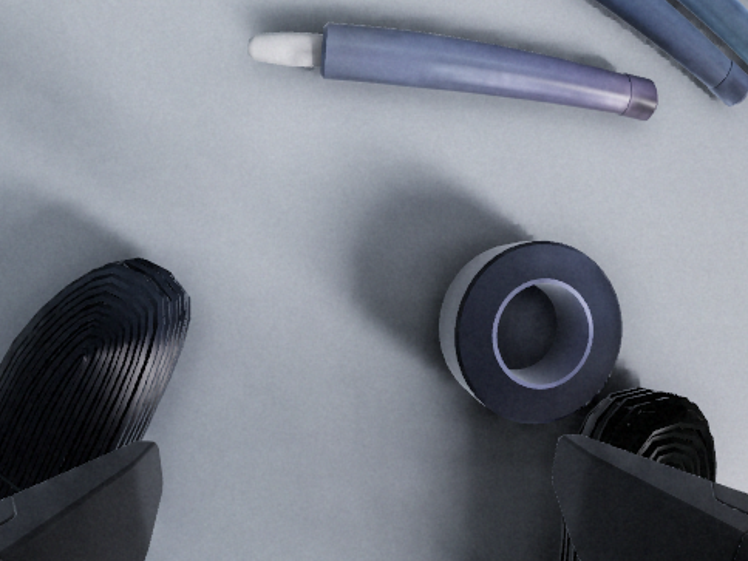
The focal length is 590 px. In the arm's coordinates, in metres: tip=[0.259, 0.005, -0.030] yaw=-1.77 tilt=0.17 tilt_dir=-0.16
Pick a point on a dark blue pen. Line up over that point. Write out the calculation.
Dark blue pen: pixel (659, 20)
Where the gripper would land: (348, 396)
Error right in the image ≈ 0.100 m
Error up in the image ≈ 0.116 m
Image right, in the arm's axes = (cos(yaw), sin(yaw)) = (cos(-1.77), sin(-1.77)) = (-0.198, -0.980)
Image up, in the arm's axes = (-sin(yaw), cos(yaw)) = (0.980, -0.198)
Move = error right × image right + error up × image up = 0.100 × (-0.198, -0.980) + 0.116 × (0.980, -0.198) = (0.094, -0.121) m
Target = tip + move = (0.259, 0.005) + (0.094, -0.121) = (0.353, -0.116) m
Length of the move = √(0.094² + (-0.121)²) = 0.153 m
Lined up before the move (within 0.02 m)? 0.153 ≥ 0.02, so no
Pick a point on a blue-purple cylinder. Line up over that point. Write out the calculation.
Blue-purple cylinder: pixel (337, 51)
Where the gripper would land: (348, 396)
Error right in the image ≈ -0.003 m
Error up in the image ≈ 0.096 m
Image right, in the arm's axes = (cos(yaw), sin(yaw)) = (cos(-1.77), sin(-1.77)) = (-0.198, -0.980)
Image up, in the arm's axes = (-sin(yaw), cos(yaw)) = (0.980, -0.198)
Move = error right × image right + error up × image up = -0.003 × (-0.198, -0.980) + 0.096 × (0.980, -0.198) = (0.095, -0.016) m
Target = tip + move = (0.259, 0.005) + (0.095, -0.016) = (0.354, -0.011) m
Length of the move = √(0.095² + (-0.016)²) = 0.096 m
Lined up before the move (within 0.02 m)? 0.096 ≥ 0.02, so no
